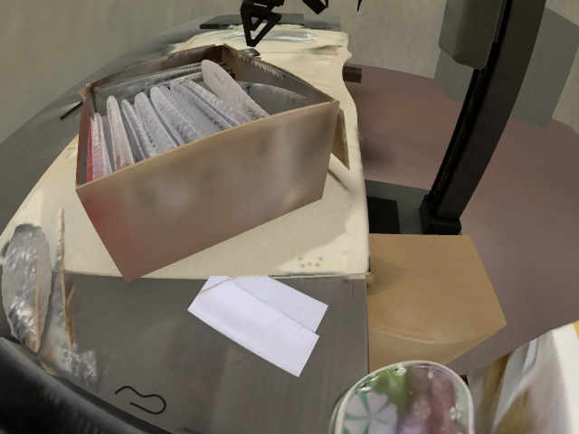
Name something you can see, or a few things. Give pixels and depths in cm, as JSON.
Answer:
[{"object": "clear plastic packet", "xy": [140, 139], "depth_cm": 20.7}, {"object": "folded white paper", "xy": [267, 315], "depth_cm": 21.6}, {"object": "clear plastic packaging", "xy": [23, 300], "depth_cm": 18.5}, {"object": "brown cardboard packing box", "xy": [254, 182], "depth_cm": 23.6}]

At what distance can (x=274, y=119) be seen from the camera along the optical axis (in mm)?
205

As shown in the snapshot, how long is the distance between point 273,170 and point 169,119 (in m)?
0.106

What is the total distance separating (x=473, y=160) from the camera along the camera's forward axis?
0.731 metres

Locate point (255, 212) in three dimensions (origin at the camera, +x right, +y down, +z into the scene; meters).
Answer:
(-0.031, -0.004, 0.262)

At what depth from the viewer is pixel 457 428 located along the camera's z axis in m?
0.113

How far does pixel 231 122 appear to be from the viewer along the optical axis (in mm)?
232

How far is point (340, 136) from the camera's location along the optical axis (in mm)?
272

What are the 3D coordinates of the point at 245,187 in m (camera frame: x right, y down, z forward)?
(-0.036, -0.024, 0.235)

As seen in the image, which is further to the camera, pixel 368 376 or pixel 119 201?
pixel 119 201

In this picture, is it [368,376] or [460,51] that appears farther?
[460,51]

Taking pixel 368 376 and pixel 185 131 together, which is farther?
pixel 185 131

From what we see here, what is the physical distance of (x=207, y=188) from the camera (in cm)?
21.2

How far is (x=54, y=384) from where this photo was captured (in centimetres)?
12.9

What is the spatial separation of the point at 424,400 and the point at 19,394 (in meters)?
0.274

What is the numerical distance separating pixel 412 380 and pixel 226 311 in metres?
0.145

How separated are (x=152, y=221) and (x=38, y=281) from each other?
0.516 ft

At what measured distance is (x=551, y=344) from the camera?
92 millimetres
